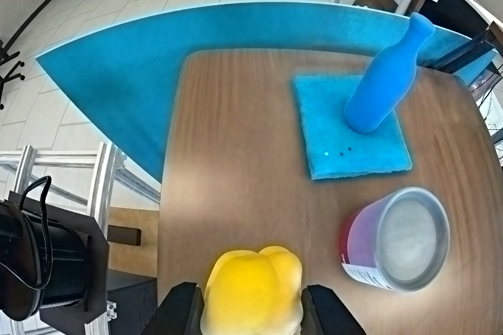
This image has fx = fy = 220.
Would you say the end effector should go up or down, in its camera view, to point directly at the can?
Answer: Up from the camera's view.
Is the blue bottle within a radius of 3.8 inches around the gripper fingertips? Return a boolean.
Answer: False
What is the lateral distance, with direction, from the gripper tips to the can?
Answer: Just about 3.1 inches to the right.
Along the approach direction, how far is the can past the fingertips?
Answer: 0.9 inches from the fingertips.
